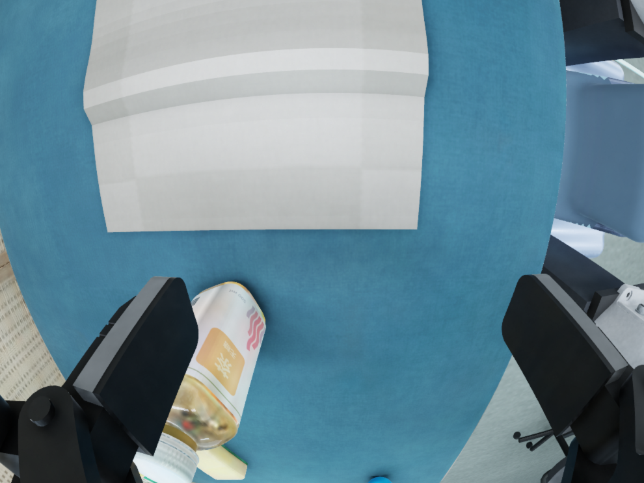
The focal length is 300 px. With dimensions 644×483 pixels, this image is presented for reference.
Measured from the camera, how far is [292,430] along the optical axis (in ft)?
1.162

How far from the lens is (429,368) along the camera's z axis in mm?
305

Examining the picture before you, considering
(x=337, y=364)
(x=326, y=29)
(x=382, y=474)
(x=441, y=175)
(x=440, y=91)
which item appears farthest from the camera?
(x=382, y=474)

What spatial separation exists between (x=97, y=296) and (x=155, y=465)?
258 millimetres

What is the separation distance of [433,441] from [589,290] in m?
0.324

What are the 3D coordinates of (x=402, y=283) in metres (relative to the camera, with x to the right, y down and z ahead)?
(0.074, 0.038, 0.265)

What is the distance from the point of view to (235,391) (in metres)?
0.178

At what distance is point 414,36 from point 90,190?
326mm

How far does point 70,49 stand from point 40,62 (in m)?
0.057

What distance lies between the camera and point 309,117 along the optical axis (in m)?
0.213

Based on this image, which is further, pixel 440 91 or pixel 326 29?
pixel 440 91

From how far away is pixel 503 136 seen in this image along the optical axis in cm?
21.3

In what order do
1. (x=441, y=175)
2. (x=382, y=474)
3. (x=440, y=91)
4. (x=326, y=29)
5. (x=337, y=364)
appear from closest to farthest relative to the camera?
(x=326, y=29), (x=440, y=91), (x=441, y=175), (x=337, y=364), (x=382, y=474)

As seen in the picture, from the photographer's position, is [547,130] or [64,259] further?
[64,259]

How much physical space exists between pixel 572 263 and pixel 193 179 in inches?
21.85

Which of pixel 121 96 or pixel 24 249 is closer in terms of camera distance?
pixel 121 96

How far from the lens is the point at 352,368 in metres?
0.305

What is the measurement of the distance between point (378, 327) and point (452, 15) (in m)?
0.292

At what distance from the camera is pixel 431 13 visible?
179mm

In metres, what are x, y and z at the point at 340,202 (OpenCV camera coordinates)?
(0.015, -0.031, 0.237)

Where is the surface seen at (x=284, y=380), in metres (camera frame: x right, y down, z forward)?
(-0.043, 0.159, 0.315)

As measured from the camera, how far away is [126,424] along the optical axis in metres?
0.037

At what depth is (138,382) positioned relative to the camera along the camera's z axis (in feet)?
0.144
